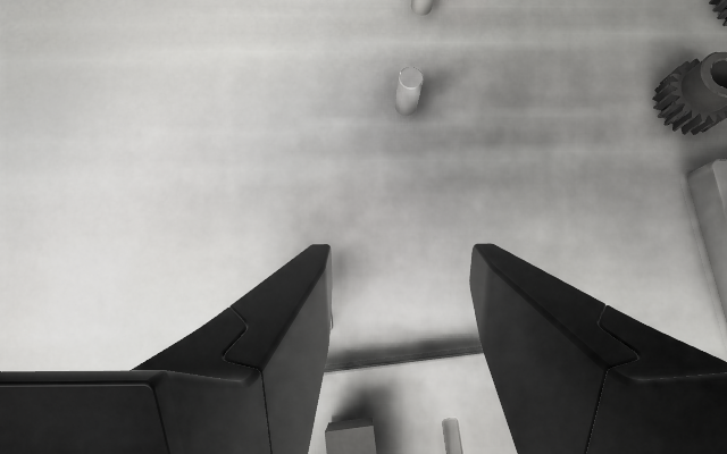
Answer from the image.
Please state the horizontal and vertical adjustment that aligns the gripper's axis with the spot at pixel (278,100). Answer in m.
0.037 metres left and 0.019 metres up.
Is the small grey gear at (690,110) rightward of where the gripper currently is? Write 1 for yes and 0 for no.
1
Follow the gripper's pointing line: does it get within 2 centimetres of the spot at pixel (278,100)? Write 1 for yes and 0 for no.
0
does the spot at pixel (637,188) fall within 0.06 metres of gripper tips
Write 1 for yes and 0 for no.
0
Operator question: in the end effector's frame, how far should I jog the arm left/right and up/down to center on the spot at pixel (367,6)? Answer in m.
0.007 metres left and 0.048 metres up.
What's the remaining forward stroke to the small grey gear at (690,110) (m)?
0.069 metres.
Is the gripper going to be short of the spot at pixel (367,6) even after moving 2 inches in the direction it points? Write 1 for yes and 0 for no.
1
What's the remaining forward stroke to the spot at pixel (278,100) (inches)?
3.2 inches.
